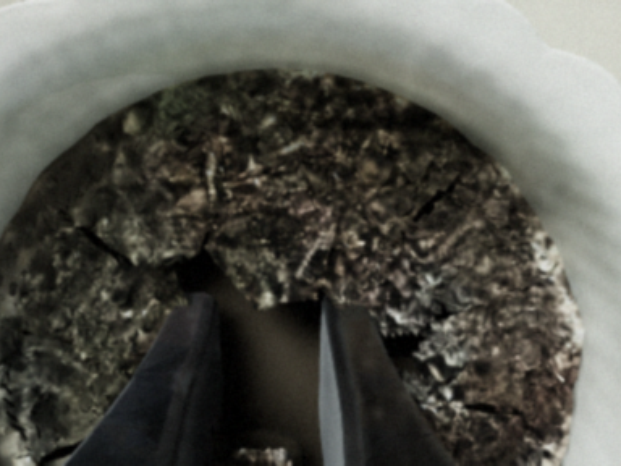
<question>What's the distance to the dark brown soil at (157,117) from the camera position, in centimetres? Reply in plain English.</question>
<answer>The estimated depth of the dark brown soil at (157,117) from the camera is 12.0 centimeters.</answer>
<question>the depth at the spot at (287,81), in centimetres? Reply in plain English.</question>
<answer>In this image, the depth of the spot at (287,81) is roughly 11.9 centimeters.</answer>
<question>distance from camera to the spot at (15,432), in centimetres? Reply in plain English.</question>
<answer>The spot at (15,432) is at a depth of 12.6 centimeters.</answer>
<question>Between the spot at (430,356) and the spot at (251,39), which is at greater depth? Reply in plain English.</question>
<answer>Of the spot at (430,356) and the spot at (251,39), the one with the larger depth is the spot at (430,356).</answer>
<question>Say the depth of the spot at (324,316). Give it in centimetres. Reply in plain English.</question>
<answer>The distance between the lens and the spot at (324,316) is 12.4 centimeters.</answer>
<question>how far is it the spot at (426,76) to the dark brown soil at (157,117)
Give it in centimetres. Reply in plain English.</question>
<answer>The distance of the spot at (426,76) from the dark brown soil at (157,117) is about 4.4 centimeters.</answer>
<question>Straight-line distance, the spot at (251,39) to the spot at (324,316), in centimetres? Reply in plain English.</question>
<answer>The straight-line distance between the spot at (251,39) and the spot at (324,316) is 4.8 centimeters.</answer>
